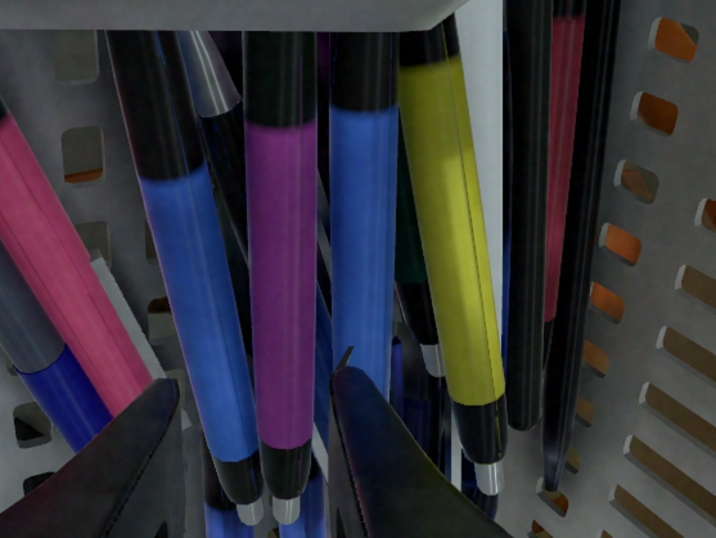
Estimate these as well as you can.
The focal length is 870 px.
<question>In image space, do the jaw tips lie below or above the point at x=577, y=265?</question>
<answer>below</answer>
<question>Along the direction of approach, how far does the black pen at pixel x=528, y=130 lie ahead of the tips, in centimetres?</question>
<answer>6</answer>
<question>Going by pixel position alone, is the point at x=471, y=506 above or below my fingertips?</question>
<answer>below</answer>
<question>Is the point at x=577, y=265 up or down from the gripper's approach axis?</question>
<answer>down</answer>
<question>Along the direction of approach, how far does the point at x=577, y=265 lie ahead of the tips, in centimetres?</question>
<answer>7</answer>
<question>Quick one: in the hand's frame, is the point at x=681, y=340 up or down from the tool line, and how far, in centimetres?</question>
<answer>21 down</answer>
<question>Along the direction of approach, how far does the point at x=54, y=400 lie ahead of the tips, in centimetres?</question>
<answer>3</answer>
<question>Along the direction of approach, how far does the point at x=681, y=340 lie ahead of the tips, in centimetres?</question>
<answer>30</answer>
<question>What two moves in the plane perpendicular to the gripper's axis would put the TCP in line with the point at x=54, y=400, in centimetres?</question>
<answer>4 left and 3 down</answer>
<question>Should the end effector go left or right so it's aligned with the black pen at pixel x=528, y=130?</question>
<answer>right</answer>
